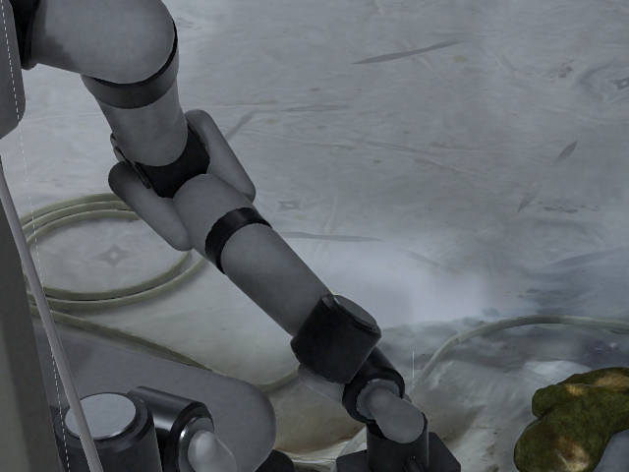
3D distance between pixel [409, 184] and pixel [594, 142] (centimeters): 26
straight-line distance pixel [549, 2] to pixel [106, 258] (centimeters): 92
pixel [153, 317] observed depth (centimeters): 230
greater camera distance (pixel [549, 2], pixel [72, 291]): pixel [549, 2]
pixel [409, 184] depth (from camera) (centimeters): 254
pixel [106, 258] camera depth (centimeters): 242
